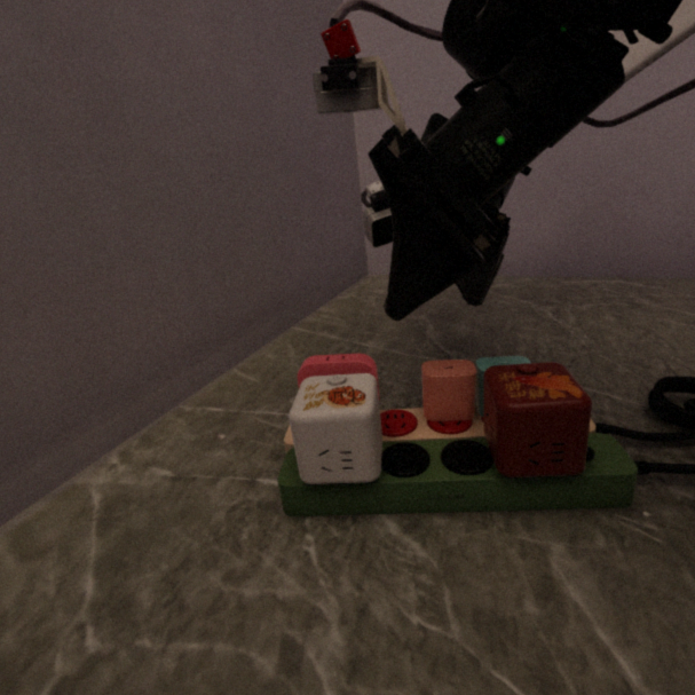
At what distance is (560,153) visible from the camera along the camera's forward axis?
29.24 inches

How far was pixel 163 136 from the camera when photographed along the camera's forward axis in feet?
1.583

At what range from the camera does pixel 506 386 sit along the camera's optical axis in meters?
0.277

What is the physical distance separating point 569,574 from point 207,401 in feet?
1.265

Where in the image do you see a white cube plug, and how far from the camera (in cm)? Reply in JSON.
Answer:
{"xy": [321, 440], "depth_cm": 28.2}

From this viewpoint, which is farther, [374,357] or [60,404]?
[374,357]

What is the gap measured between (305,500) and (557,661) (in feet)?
0.562

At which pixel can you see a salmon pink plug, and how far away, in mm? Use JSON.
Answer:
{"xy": [458, 379], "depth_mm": 331}

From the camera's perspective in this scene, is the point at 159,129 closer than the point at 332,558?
No

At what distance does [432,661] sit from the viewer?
0.222 metres

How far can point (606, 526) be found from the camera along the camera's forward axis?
279 millimetres

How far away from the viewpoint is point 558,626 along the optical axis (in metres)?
0.228

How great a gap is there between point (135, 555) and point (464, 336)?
0.441m

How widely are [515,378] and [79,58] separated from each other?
0.480 meters

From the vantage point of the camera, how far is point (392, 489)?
30.1 cm

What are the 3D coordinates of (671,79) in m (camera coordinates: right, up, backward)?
(0.520, 0.430, -0.635)

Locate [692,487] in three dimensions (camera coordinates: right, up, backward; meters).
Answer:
(0.245, -0.098, -0.298)

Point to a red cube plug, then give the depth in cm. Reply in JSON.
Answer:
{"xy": [547, 425], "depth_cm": 26.0}

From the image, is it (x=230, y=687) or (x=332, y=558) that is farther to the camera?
(x=332, y=558)

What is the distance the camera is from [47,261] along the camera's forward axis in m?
0.396
